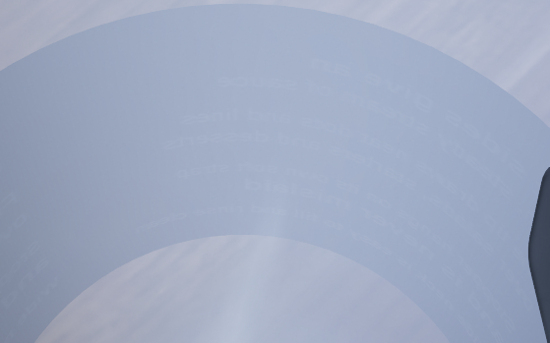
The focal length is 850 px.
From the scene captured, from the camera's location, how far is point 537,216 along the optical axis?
0.074 meters

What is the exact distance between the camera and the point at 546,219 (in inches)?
2.82

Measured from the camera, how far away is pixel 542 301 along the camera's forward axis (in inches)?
2.85

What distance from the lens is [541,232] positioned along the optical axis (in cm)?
7.3

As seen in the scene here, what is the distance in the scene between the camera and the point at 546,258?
2.82 inches

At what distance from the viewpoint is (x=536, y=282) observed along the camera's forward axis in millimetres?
74

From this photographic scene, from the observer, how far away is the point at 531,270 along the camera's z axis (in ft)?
0.247
